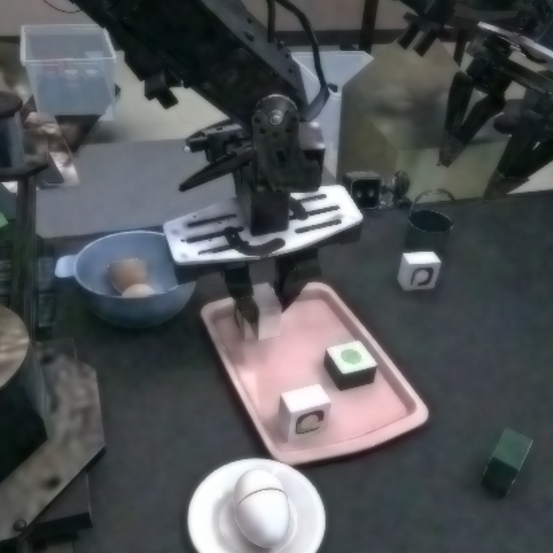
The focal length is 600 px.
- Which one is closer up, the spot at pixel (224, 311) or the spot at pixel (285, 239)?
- The spot at pixel (285, 239) is closest.
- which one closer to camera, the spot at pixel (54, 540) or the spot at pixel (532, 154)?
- The spot at pixel (54, 540).
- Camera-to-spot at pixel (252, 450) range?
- Maybe 48.7 centimetres.
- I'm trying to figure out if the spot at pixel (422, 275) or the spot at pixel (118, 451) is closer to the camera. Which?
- Closer: the spot at pixel (118, 451)
